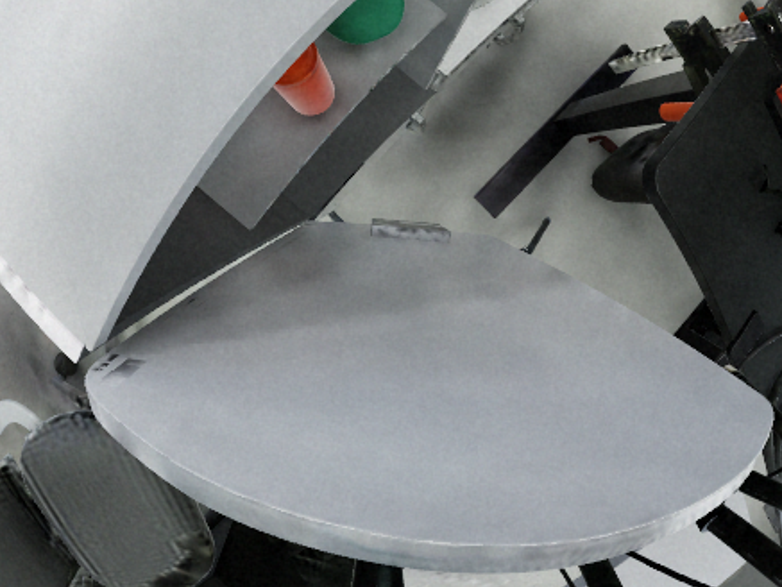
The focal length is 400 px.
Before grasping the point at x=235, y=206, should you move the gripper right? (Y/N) N
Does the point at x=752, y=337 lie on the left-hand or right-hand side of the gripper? right
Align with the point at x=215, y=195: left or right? left
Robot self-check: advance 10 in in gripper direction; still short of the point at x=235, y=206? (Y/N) N
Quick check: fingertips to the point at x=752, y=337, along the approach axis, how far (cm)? 14.0 cm
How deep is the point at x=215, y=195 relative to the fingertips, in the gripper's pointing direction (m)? 0.206 m
